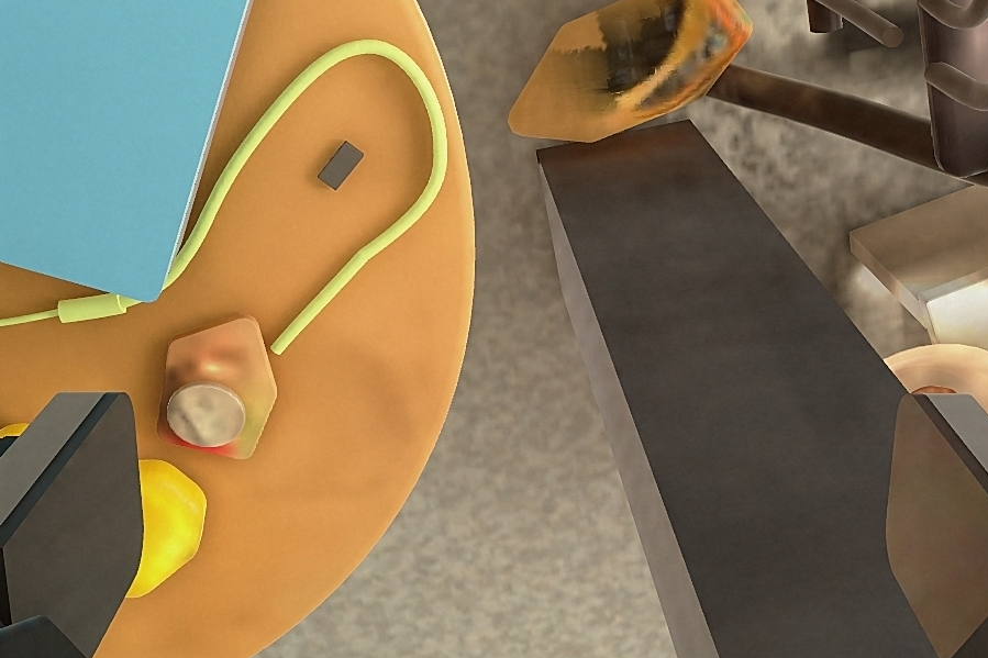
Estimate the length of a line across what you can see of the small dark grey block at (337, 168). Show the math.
Actual size: about 1.2 cm
Endpoints: (326, 183), (355, 147)
Size in pixels = sqrt((355 - 326)^2 + (183 - 147)^2) = 46 px
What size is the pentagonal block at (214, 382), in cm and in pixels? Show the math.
Actual size: about 3.0 cm
Endpoints: (163, 375), (276, 391)
Size in pixels = sqrt((276 - 163)^2 + (391 - 375)^2) = 114 px
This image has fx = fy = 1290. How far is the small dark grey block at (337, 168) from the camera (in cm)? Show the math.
Distance from the camera = focal length * actual size / size in pixels = 1290 * 1.2 / 46 = 33.7 cm
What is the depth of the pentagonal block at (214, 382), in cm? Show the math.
Distance from the camera = focal length * actual size / size in pixels = 1290 * 3.0 / 114 = 33.9 cm
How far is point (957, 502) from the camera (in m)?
0.126
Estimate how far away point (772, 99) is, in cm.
104.5
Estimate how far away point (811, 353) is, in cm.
72.0
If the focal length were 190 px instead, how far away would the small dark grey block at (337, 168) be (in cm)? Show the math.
Distance from the camera = focal length * actual size / size in pixels = 190 * 1.2 / 46 = 5.0 cm
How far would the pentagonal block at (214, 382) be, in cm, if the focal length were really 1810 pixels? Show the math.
Distance from the camera = focal length * actual size / size in pixels = 1810 * 3.0 / 114 = 47.6 cm
